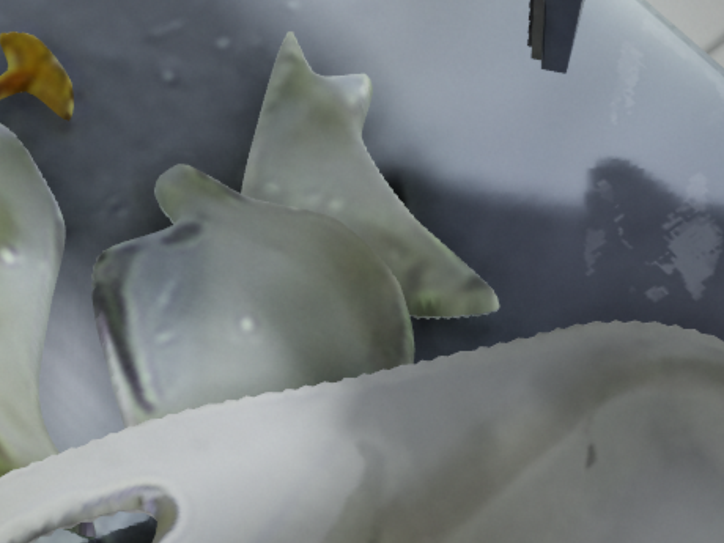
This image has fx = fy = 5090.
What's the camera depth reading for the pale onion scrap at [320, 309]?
940 mm
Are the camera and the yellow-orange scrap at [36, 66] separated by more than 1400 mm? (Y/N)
N
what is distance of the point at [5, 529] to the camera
897 mm
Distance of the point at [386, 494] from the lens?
902 mm
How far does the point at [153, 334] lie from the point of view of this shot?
937 mm
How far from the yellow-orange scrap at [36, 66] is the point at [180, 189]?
45 mm
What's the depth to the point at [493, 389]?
915 mm
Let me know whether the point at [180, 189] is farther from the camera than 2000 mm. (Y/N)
N
